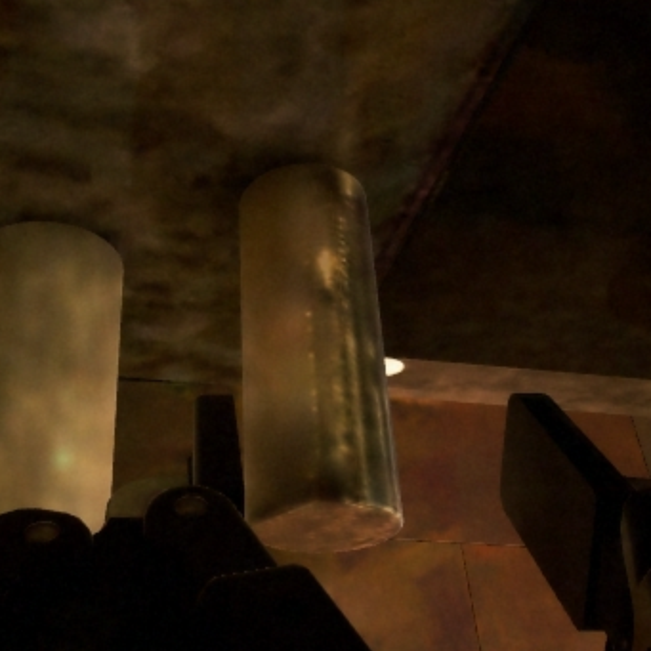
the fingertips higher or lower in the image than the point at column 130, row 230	Lower.
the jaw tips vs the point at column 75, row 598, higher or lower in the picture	Higher.
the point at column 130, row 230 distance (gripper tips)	0.090 metres.
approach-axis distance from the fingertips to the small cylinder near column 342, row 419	0.009 metres.
